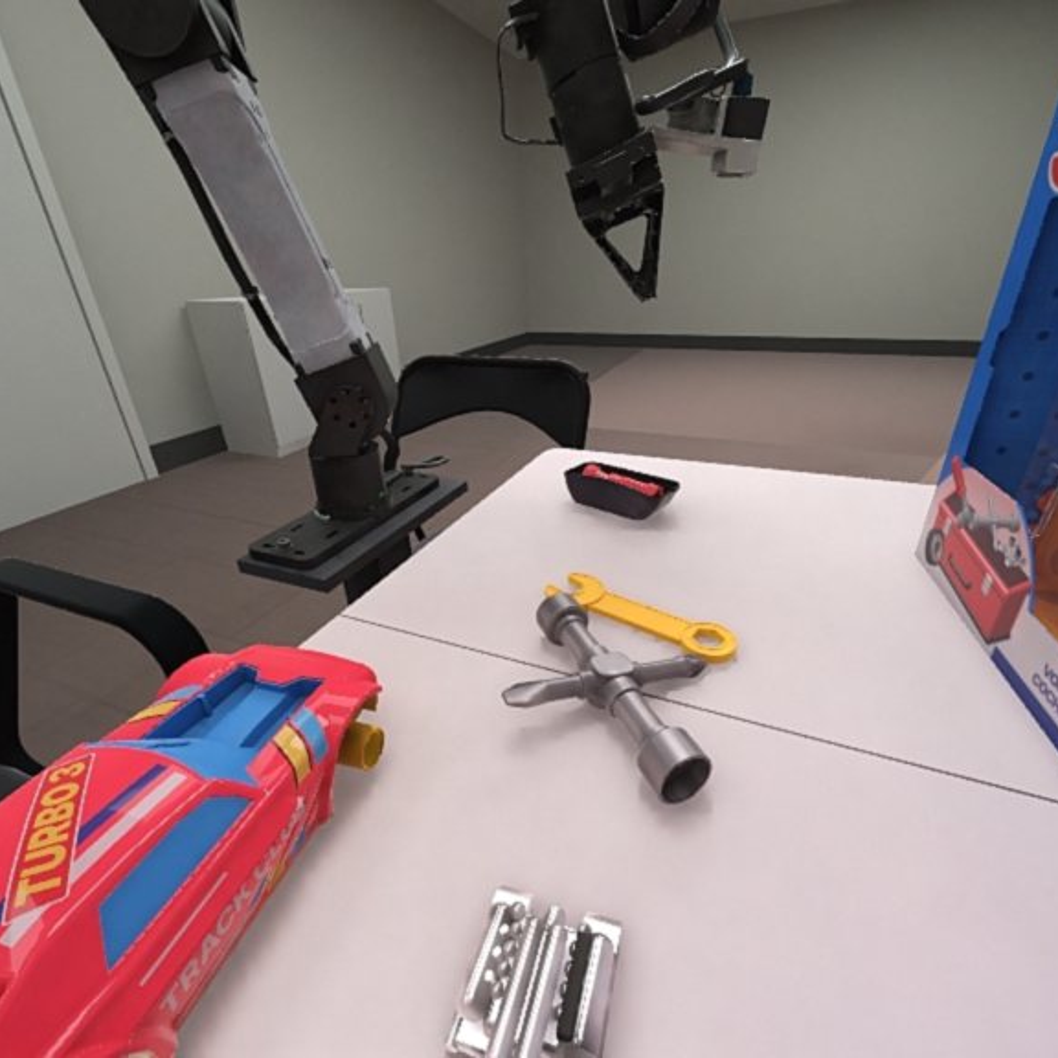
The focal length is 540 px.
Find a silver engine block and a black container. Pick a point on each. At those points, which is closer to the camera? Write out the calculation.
Silver engine block: pixel (522, 987), depth ≈ 16.8 cm
Black container: pixel (623, 504), depth ≈ 50.4 cm
Depths: 16.8 < 50.4
Closer: silver engine block
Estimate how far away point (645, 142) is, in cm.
36.7
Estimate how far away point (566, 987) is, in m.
0.17
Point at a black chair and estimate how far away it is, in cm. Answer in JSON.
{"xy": [498, 386], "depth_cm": 110.7}
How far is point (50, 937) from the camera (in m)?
0.15
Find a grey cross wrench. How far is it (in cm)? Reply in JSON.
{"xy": [608, 671], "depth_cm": 28.6}
